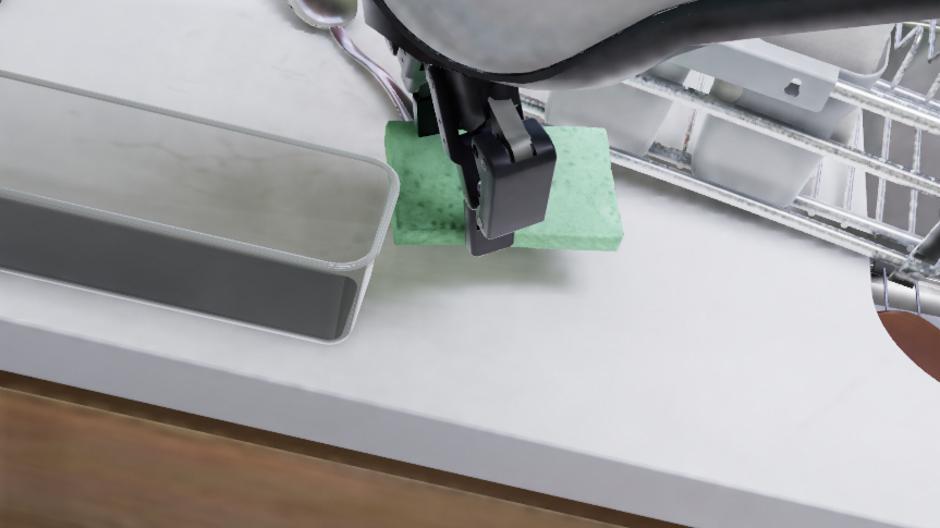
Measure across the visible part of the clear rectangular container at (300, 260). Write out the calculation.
Actual span ≈ 8.9 cm
Edges: (158, 306), (203, 116)
Span in the image = √((203 - 158)² + (306 - 116)²) = 195 px
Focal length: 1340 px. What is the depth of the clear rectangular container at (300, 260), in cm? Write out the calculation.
Distance = focal length × actual span / span in the image = 1340 × 8.9 / 195 = 61.2 cm
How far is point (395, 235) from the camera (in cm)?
60.9
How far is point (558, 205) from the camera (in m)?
0.63
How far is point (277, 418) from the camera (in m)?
0.61
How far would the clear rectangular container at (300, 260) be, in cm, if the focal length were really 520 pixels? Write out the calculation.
Distance = focal length × actual span / span in the image = 520 × 8.9 / 195 = 23.7 cm
